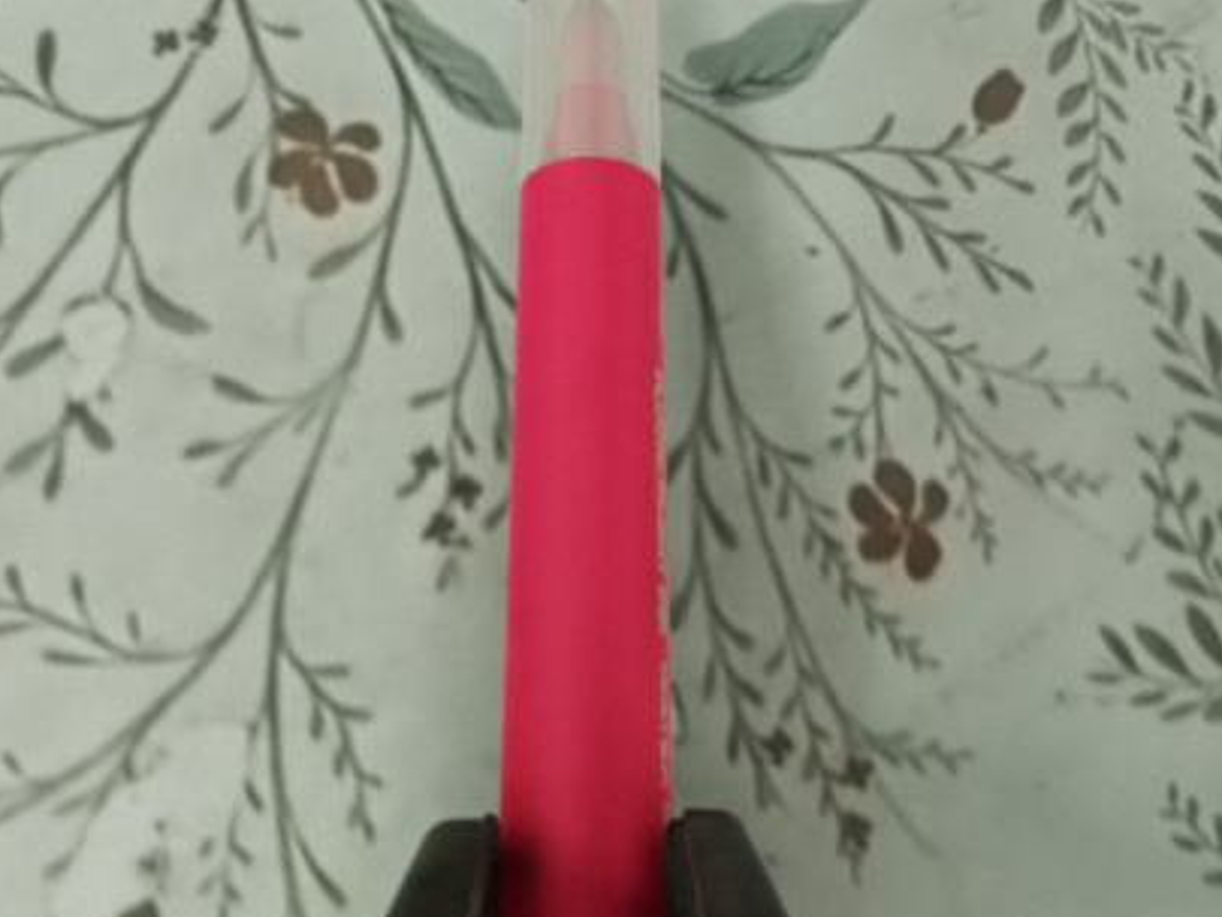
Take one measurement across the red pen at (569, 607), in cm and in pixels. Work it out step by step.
Actual size ≈ 1.5 cm
Edge pixels: (507, 607), (669, 609)
Size in the image = √((669 − 507)² + (609 − 607)²) = 162 px
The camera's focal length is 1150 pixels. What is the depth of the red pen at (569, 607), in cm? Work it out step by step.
Depth = focal length × actual size / size in the image = 1150 × 1.5 / 162 = 10.6 cm
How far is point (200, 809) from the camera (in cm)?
13.4
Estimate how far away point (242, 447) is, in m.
0.146
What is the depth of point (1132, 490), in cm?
15.5
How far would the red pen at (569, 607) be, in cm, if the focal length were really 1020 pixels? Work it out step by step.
Depth = focal length × actual size / size in the image = 1020 × 1.5 / 162 = 9.4 cm
